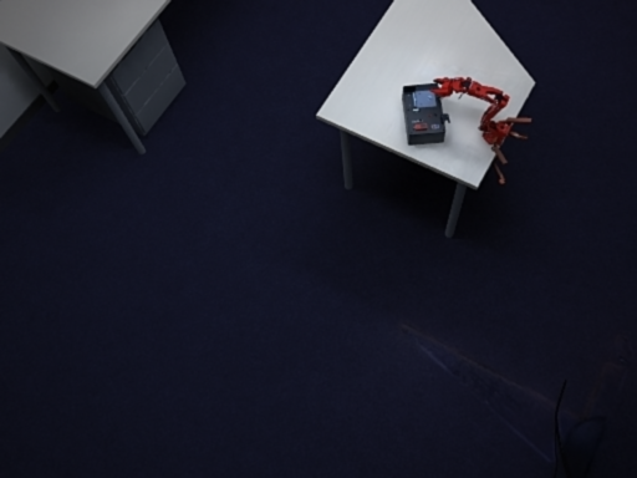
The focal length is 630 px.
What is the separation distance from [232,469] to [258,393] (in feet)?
1.190

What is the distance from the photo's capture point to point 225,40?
3.979 m

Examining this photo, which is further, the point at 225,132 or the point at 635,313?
the point at 225,132

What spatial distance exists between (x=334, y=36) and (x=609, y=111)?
5.522 ft

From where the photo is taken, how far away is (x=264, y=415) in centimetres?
299.5

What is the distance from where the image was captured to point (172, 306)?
3261 mm

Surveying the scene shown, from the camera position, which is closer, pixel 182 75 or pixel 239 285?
pixel 239 285

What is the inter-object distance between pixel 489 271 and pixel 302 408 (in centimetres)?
116.6

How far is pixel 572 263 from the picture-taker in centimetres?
318.7

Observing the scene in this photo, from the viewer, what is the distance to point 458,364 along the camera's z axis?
302.2 centimetres

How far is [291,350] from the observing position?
3115 millimetres

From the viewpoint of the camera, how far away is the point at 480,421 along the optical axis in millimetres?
2905

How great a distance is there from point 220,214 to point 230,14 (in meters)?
1.457

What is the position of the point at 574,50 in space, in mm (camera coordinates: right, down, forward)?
(1525, -1124, 3734)

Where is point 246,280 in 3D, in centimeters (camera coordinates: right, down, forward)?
(-37.6, 21.9, 328.8)

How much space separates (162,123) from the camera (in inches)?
147.62

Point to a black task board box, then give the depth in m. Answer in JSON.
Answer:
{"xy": [427, 121], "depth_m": 2.649}

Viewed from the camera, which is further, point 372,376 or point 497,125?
point 372,376
